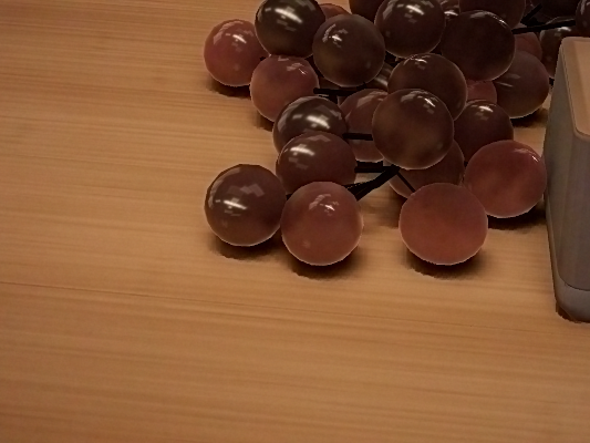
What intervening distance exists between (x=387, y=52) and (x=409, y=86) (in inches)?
1.81

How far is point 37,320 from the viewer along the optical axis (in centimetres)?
27.1

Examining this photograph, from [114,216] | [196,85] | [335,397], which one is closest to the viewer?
[335,397]

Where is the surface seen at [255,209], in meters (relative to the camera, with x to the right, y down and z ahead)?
(-0.008, -0.002, 0.286)

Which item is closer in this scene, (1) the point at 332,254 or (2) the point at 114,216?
(1) the point at 332,254

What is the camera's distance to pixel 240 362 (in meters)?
0.261

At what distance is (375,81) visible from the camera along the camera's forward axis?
0.333 meters

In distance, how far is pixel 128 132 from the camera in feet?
1.111

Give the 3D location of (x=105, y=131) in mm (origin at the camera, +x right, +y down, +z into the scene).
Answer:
(-43, -21, 339)

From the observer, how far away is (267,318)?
0.274 m

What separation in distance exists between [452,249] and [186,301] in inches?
2.05

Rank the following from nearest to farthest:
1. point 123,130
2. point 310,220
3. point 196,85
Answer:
point 310,220 < point 123,130 < point 196,85

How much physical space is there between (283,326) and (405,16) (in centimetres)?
9.7

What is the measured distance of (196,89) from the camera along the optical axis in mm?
360

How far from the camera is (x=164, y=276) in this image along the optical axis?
285mm

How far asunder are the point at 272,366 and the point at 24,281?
54mm

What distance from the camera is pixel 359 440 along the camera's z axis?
0.243m

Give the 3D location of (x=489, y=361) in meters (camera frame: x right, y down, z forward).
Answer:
(0.035, 0.025, 0.264)

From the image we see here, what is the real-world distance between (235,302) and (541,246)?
66 millimetres

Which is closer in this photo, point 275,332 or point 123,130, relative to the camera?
point 275,332

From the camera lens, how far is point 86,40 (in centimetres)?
38.4

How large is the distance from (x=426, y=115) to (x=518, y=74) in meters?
0.060

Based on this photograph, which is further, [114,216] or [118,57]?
[118,57]
